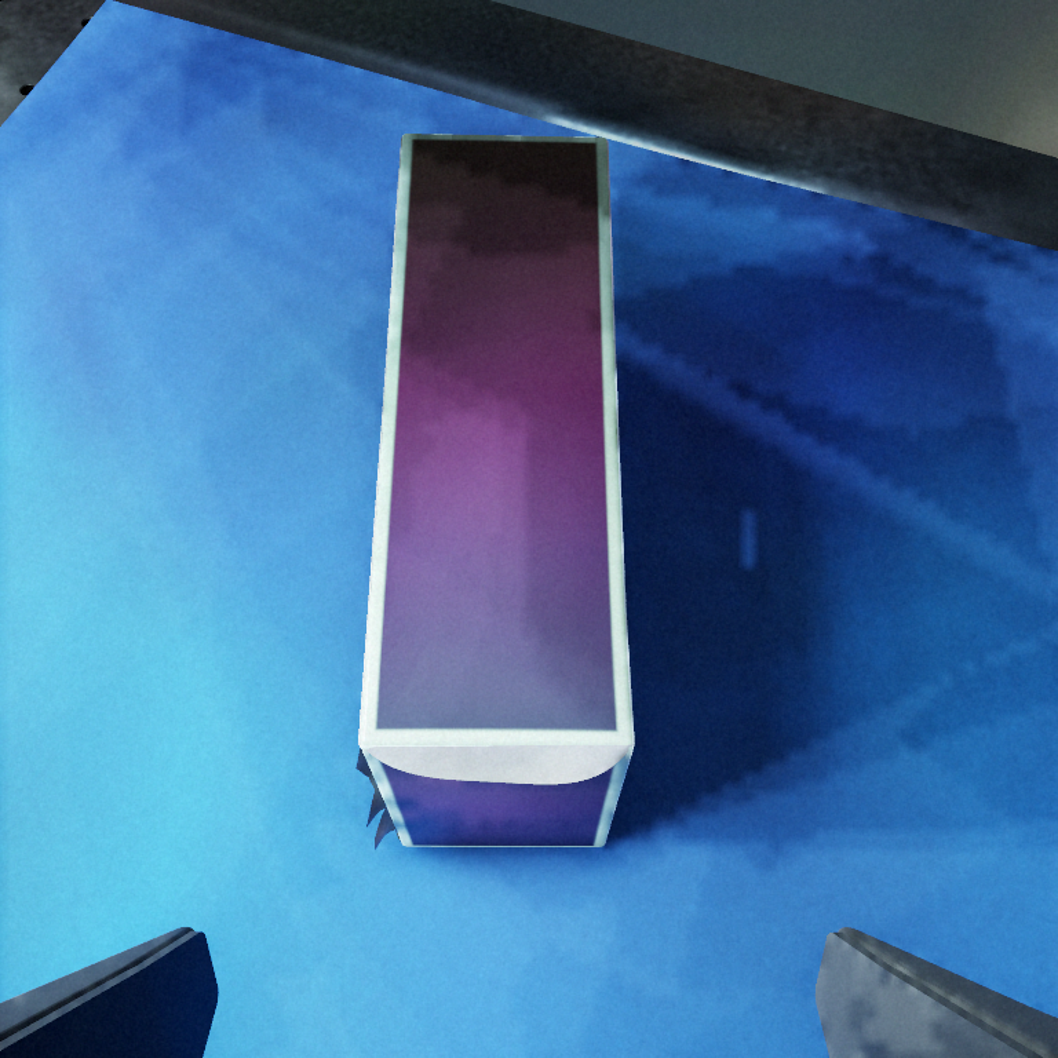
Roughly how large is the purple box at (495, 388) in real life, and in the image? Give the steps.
Physical span: about 12.6 cm
Edge pixels: (495, 135), (495, 847)
Span in pixels = 847 - 135 = 712 px
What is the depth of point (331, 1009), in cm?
18.6
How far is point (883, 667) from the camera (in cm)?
21.6
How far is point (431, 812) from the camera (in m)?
0.176
